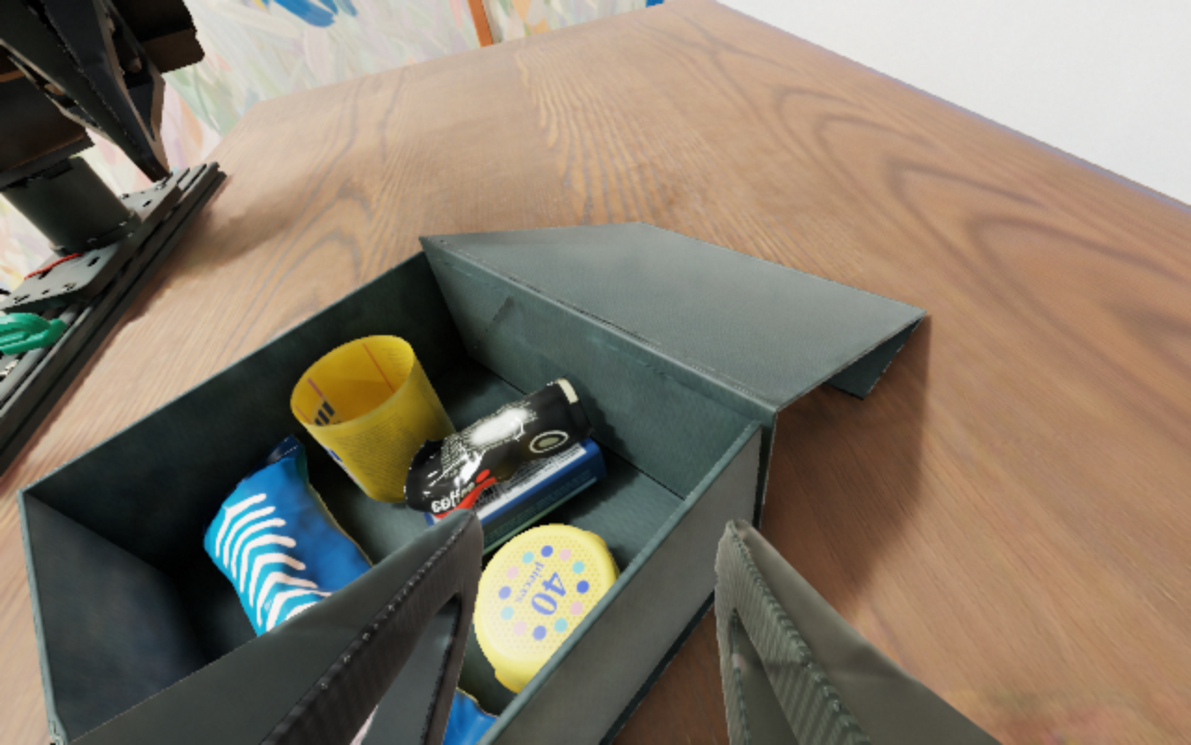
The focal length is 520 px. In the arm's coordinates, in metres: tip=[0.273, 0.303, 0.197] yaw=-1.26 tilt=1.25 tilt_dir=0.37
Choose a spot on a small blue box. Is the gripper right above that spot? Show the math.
Small blue box: pixel (546, 488)
Going straight down, the gripper lands at: (655, 702)
Gap right in the image: about -0.043 m
Gap up in the image: about 0.071 m
Image right, in the arm's axes = (cos(yaw), sin(yaw)) = (cos(-1.26), sin(-1.26)) = (0.306, -0.952)
Image up, in the arm's axes = (-sin(yaw), cos(yaw)) = (0.952, 0.306)
Move = gap right * image right + gap up * image up = -0.043 * (0.306, -0.952) + 0.071 * (0.952, 0.306) = (0.054, 0.063) m
Goal = tip + move = (0.273, 0.303) + (0.054, 0.063) = (0.327, 0.366) m
Length of the move = sqrt(0.054^2 + 0.063^2) = 0.083 m
Lined up (within 0.02 m)? 0.083 >= 0.02, so no
